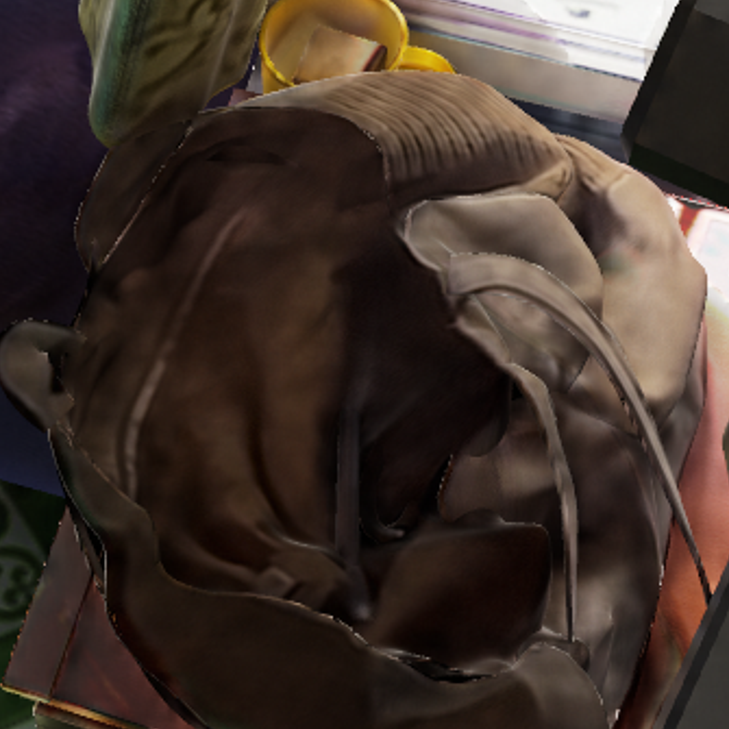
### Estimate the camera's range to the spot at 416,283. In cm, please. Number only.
78.4

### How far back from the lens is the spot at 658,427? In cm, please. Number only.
80.9

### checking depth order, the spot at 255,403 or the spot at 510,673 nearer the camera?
spot at 510,673

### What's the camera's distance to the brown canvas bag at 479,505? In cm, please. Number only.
78.1

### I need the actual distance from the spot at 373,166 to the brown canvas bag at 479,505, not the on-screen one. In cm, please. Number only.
15.2

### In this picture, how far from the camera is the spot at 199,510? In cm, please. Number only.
78.7

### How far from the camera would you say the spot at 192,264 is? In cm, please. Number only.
87.0

